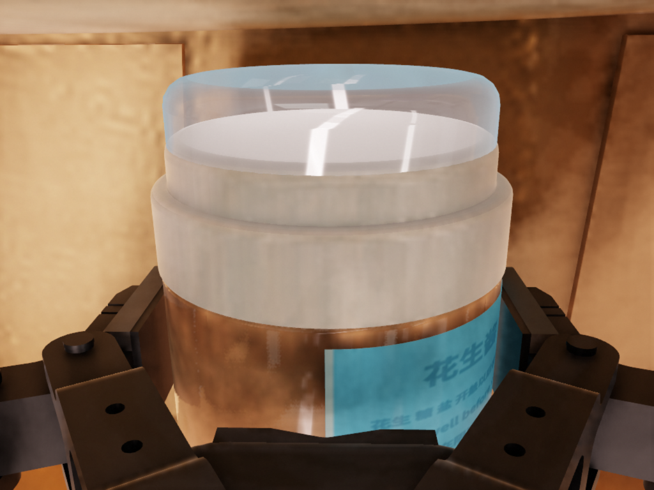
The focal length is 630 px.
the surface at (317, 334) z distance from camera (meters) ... 0.102
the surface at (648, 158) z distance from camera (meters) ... 0.172
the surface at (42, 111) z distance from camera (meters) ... 0.170
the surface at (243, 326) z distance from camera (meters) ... 0.105
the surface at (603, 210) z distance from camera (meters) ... 0.177
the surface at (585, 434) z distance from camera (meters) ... 0.081
